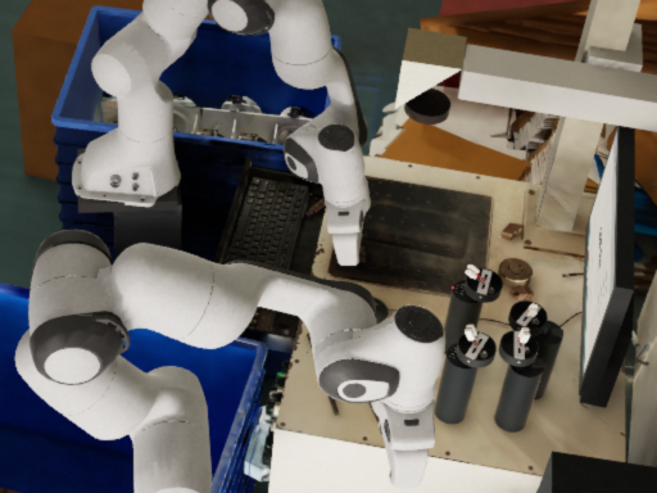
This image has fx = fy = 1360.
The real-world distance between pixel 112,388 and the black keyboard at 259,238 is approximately 1.08 meters.
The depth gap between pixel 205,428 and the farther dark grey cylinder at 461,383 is 0.44 meters.
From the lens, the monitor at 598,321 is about 2.33 meters away.
